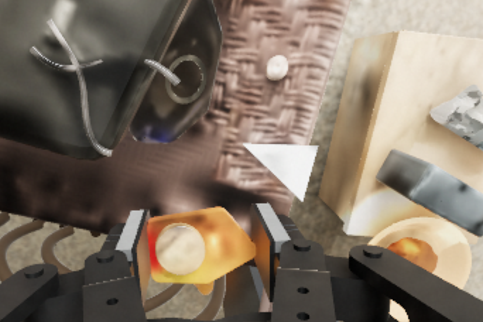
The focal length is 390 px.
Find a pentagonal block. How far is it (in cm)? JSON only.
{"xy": [178, 239], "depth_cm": 14.3}
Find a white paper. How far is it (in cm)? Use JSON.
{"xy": [300, 157], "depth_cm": 45.6}
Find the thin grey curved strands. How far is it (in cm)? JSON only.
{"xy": [82, 82], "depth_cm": 34.8}
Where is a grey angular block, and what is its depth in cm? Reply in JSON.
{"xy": [398, 174], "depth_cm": 56.9}
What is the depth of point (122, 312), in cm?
7.8
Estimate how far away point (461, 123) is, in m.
0.577
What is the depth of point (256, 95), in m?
0.439
